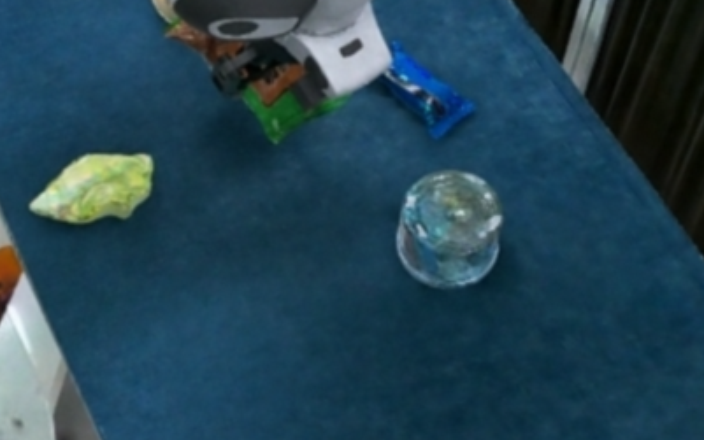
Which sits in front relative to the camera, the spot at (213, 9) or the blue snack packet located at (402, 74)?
spot at (213, 9)

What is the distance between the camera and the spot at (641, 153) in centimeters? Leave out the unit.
175

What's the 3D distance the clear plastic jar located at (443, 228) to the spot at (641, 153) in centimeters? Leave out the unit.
46

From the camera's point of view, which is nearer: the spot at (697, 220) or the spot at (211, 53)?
spot at (211, 53)

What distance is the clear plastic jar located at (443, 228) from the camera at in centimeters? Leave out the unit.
138

